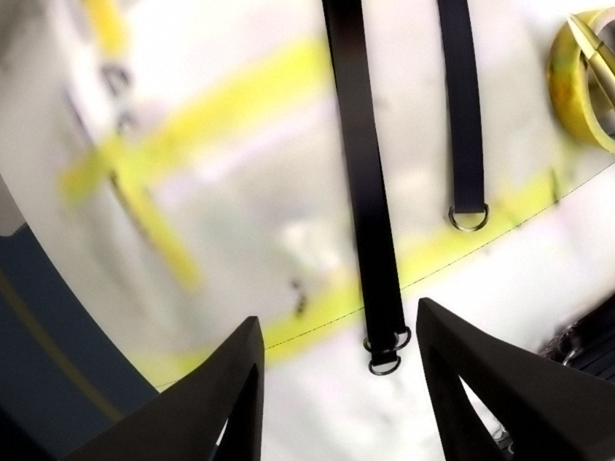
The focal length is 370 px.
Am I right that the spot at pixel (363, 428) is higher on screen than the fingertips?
no
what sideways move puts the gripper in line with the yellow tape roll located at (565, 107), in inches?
5.5 in right
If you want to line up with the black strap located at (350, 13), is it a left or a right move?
right
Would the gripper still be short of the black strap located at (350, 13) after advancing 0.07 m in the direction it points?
yes
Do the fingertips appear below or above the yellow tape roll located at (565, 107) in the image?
below
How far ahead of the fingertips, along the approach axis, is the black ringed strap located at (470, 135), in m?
0.099 m
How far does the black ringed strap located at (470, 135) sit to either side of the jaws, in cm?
8.0 cm right
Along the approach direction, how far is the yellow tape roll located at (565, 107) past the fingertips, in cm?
9.5 cm
